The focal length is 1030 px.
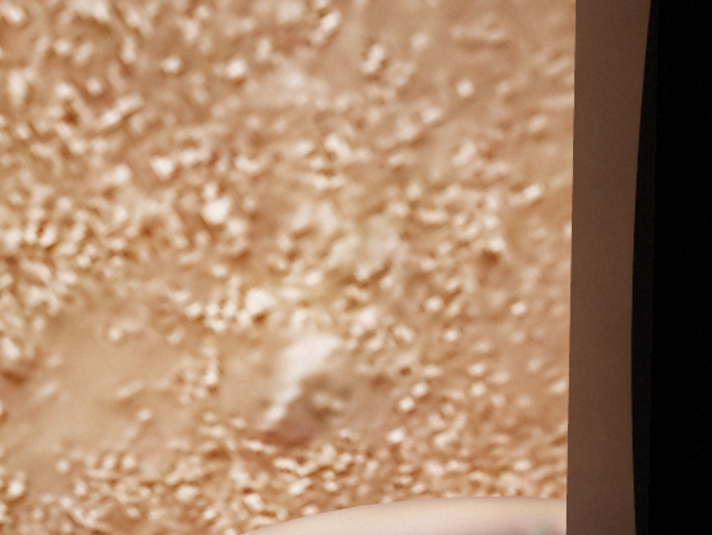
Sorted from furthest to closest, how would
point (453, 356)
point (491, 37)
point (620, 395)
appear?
point (453, 356) → point (491, 37) → point (620, 395)

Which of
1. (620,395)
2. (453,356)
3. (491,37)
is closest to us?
(620,395)

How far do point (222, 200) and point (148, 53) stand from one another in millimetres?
30

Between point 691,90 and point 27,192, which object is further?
point 27,192

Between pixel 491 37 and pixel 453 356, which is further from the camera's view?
pixel 453 356

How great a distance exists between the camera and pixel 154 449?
0.699 ft

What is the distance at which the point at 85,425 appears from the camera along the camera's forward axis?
211mm

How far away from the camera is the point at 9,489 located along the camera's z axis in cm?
21.7

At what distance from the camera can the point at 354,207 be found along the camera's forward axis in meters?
0.192

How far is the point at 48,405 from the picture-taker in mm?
210

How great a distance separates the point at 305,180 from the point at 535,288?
0.159 feet

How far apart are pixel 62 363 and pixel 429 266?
76 millimetres

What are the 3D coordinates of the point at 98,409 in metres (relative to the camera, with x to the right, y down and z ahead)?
(-0.053, 0.029, 0.210)

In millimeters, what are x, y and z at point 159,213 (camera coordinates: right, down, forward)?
(-37, -10, 194)

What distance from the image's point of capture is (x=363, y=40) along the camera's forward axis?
0.592 feet

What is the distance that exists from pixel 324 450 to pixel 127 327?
1.87 inches

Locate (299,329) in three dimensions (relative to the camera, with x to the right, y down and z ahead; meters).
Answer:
(-0.011, 0.012, 0.201)

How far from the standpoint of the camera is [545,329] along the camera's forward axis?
20.2 cm

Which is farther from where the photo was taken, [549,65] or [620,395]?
[549,65]

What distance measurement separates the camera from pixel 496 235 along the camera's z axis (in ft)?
0.638

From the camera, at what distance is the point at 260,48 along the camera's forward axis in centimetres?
18.2

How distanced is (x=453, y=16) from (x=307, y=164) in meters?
0.037

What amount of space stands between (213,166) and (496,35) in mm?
55
